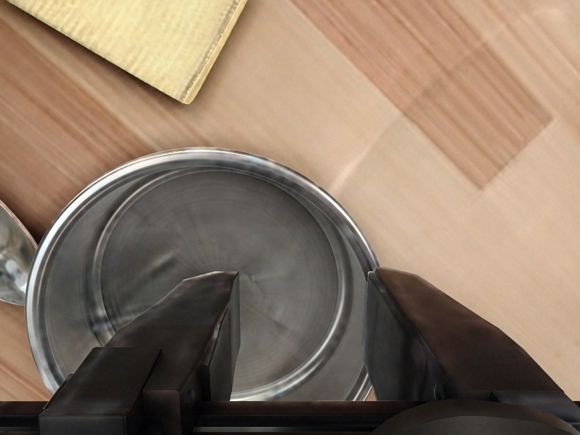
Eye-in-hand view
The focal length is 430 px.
**Question:** How far from the camera would you say point 22,284 is?
**Answer:** The camera's distance to point 22,284 comes out to 13.0 centimeters.

**Question:** Point 447,329 and point 219,245: which is further from the camera?
**Answer:** Checking point 447,329 against point 219,245, the farther from the camera turns out to be point 219,245.

**Question:** What's the camera depth reading for point 179,348?
**Answer:** Point 179,348 appears at a camera distance of 6.4 centimeters.

**Question:** Point 340,307 or point 205,43: which one is nearer the camera?
**Answer:** In the depth comparison of point 340,307 and point 205,43, the closer one is point 205,43.

